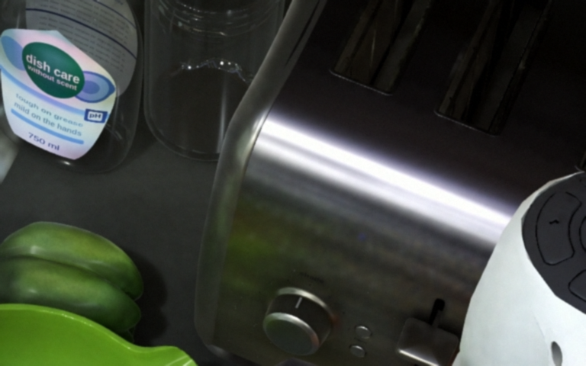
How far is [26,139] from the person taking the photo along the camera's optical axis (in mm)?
1195

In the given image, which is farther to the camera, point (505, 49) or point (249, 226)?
point (505, 49)

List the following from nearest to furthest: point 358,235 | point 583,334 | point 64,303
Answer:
point 583,334 < point 358,235 < point 64,303

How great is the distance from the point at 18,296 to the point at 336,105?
0.689 ft

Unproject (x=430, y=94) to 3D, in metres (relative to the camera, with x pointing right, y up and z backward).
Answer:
(0.068, 0.044, -1.007)

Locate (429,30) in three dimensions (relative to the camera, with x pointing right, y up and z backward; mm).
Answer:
(69, 77, -1026)

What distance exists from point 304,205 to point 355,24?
0.319 feet

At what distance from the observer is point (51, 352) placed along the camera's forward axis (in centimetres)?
109.1

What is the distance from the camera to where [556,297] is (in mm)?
660

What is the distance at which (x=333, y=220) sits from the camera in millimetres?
1004

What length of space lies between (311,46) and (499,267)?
1.134ft

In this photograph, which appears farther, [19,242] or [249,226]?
[19,242]

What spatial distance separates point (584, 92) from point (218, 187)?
0.623ft

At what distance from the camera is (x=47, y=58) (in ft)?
3.66

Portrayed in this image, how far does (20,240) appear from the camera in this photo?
1100 millimetres

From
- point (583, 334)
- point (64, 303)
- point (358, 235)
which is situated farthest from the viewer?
point (64, 303)

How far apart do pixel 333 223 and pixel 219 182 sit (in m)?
0.06

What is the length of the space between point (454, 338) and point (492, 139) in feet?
0.34

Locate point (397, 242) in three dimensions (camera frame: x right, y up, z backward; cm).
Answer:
(5.1, -3.0, -99.8)

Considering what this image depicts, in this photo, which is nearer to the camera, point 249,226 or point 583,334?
point 583,334

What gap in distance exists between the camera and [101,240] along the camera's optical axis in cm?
111.1

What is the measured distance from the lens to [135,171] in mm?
1217

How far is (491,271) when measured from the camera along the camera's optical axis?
70.0 centimetres
